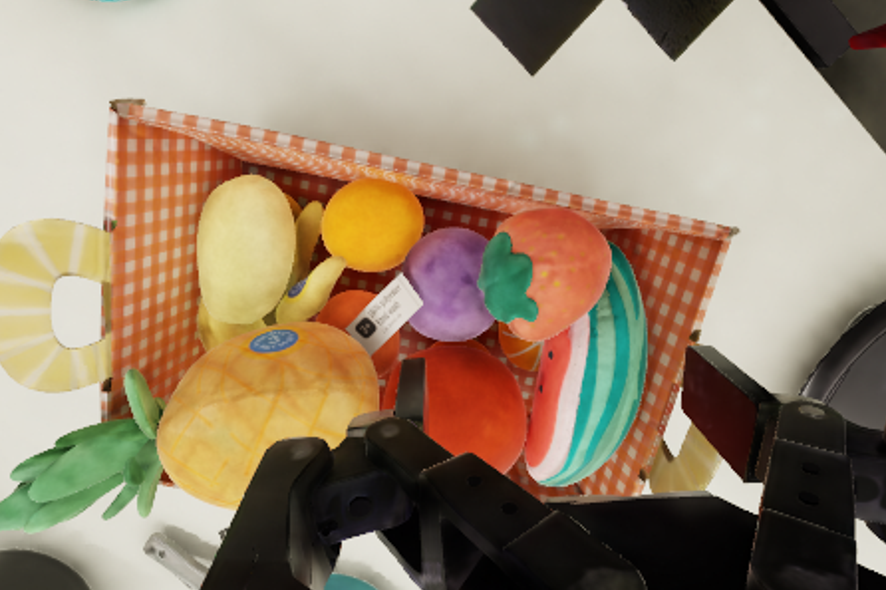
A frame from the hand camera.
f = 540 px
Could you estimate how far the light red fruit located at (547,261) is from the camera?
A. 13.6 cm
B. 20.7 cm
B.
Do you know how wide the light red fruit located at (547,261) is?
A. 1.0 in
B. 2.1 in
B.
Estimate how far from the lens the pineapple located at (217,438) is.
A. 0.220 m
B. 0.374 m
A.
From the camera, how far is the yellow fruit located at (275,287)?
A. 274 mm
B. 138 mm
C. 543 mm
A.
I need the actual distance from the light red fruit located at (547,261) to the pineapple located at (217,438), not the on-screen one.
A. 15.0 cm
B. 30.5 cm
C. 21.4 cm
A.
